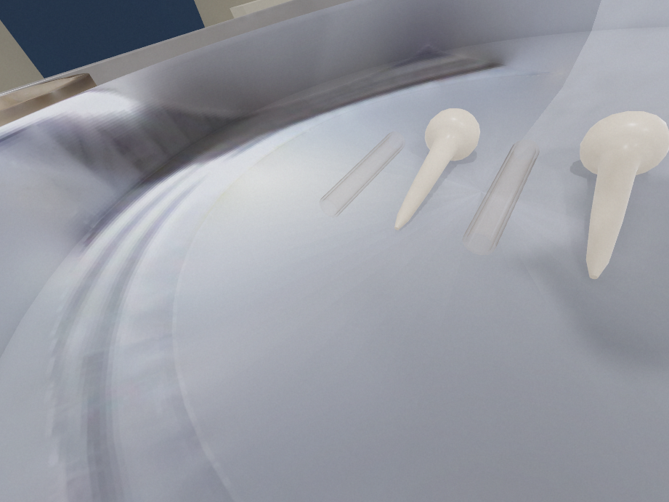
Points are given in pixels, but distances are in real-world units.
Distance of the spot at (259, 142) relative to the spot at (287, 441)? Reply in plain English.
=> The distance of the spot at (287, 441) from the spot at (259, 142) is about 11.5 centimeters.
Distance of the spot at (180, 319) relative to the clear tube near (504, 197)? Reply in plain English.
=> The distance of the clear tube near (504, 197) from the spot at (180, 319) is about 7.8 centimeters.
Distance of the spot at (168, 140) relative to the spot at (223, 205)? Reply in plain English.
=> The distance of the spot at (223, 205) from the spot at (168, 140) is about 4.0 centimeters.
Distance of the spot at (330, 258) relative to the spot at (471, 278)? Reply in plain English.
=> The distance of the spot at (471, 278) from the spot at (330, 258) is about 3.2 centimeters.
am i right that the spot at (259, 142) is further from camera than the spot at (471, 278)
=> yes
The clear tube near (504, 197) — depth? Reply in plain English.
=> The distance from the camera to the clear tube near (504, 197) is 7.0 centimeters.
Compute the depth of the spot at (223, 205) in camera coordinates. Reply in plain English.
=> In camera coordinates, the spot at (223, 205) has a depth of 10.7 centimeters.
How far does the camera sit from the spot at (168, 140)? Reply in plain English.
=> The spot at (168, 140) appears at a camera distance of 12.1 centimeters.
